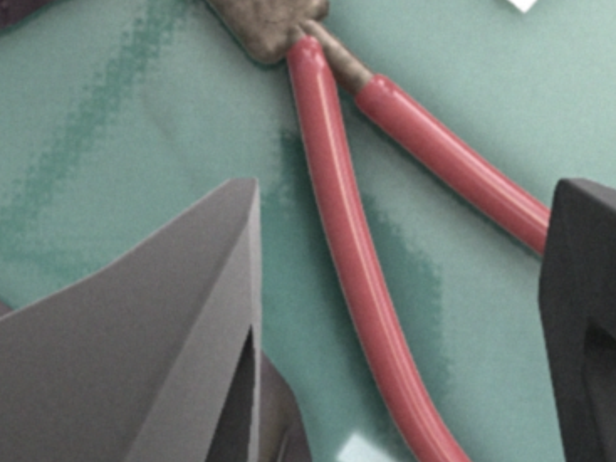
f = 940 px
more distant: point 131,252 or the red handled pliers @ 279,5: The red handled pliers @ 279,5.
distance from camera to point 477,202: 18.7 centimeters.
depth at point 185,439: 4.5 centimeters.
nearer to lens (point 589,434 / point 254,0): Point 589,434.
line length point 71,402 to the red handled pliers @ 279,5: 15.5 centimeters.
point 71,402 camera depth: 3.6 centimeters.
